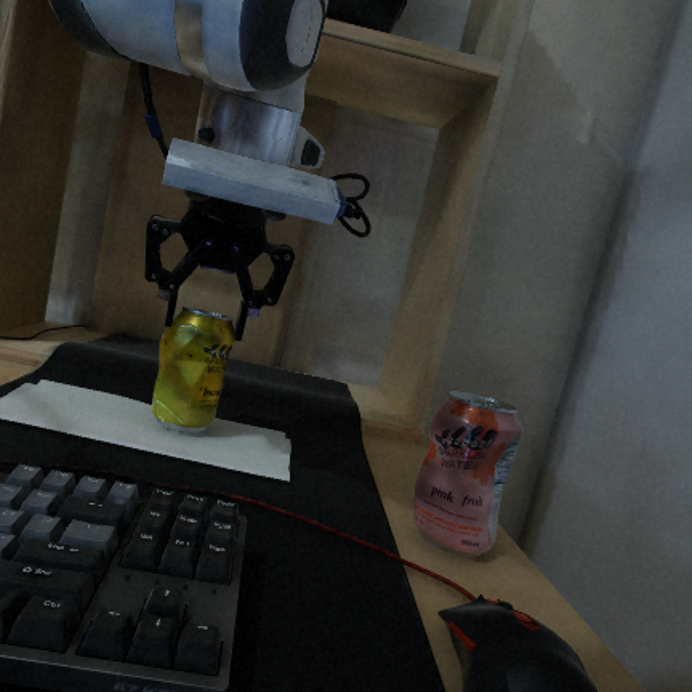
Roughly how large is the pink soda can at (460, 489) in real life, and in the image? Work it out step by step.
Actual span ≈ 12.7 cm
Endpoints: (445, 551), (485, 396)
Apparent span = √((485 - 445)² + (551 - 396)²) = 160 px
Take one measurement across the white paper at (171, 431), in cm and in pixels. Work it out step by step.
Actual span ≈ 28.7 cm
Endpoints: (6, 395), (289, 457)
Apparent span = √((289 - 6)² + (457 - 395)²) = 290 px
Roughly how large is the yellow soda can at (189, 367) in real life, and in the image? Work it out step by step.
Actual span ≈ 12.1 cm
Endpoints: (174, 429), (205, 310)
Apparent span = √((205 - 174)² + (429 - 310)²) = 123 px
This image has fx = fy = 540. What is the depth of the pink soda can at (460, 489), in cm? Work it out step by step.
Depth = focal length × actual span / apparent span = 540 × 12.7 / 160 = 42.9 cm
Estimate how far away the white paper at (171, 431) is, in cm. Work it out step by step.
Depth = focal length × actual span / apparent span = 540 × 28.7 / 290 = 53.4 cm
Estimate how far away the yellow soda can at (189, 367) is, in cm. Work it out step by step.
Depth = focal length × actual span / apparent span = 540 × 12.1 / 123 = 53.1 cm
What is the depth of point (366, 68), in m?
0.720
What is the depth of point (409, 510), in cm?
49.4
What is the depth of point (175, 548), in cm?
28.2
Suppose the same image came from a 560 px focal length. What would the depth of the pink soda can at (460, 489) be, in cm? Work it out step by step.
Depth = focal length × actual span / apparent span = 560 × 12.7 / 160 = 44.5 cm
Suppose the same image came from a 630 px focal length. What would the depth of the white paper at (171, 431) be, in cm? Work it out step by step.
Depth = focal length × actual span / apparent span = 630 × 28.7 / 290 = 62.3 cm
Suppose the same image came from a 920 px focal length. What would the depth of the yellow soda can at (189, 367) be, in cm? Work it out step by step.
Depth = focal length × actual span / apparent span = 920 × 12.1 / 123 = 90.5 cm
